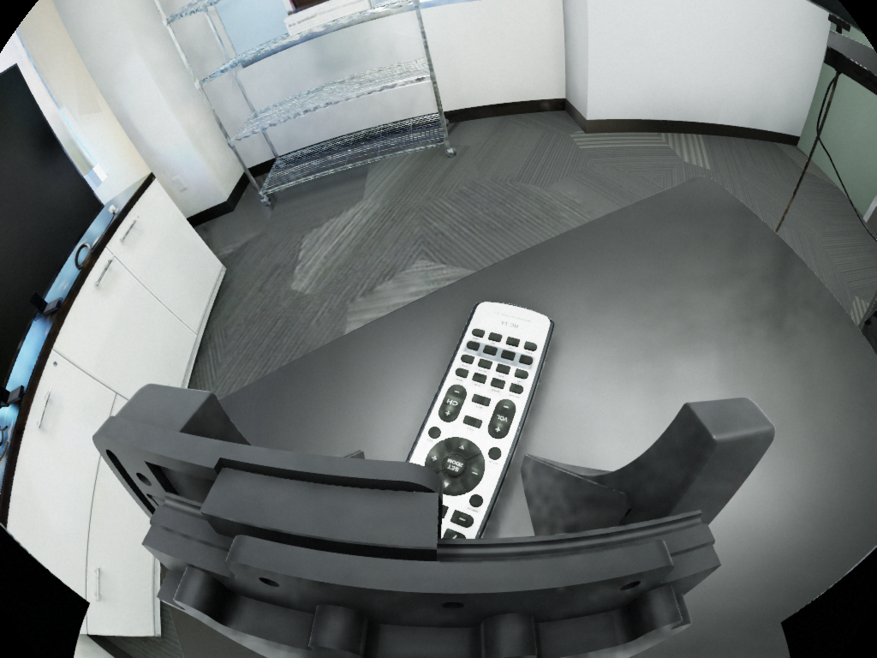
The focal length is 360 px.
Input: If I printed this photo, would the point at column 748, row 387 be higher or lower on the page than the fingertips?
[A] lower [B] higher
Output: [B]
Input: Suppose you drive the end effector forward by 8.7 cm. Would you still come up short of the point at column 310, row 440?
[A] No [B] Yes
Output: [A]
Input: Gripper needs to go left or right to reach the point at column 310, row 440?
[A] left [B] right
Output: [A]
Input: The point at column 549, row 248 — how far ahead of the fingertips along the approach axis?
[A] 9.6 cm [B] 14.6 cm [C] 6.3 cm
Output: [B]
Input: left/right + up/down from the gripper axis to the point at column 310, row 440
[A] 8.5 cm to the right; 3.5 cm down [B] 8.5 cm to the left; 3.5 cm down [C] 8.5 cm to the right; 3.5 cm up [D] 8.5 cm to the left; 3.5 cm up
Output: [B]
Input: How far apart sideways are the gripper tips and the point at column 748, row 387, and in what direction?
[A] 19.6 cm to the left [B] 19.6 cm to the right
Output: [B]
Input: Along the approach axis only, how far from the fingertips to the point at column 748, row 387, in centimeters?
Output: 2.4 cm
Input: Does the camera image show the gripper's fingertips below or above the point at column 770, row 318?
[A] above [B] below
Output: [B]
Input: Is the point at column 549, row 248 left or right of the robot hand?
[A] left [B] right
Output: [B]
